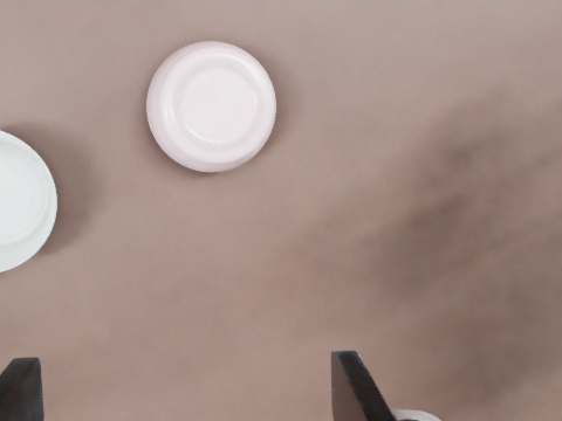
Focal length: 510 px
How wide is the pink bowl at (207,92) from the gripper's point of view in millimeters?
approximately 113mm
the depth at the pink bowl at (207,92) in millimeters?
approximately 419mm
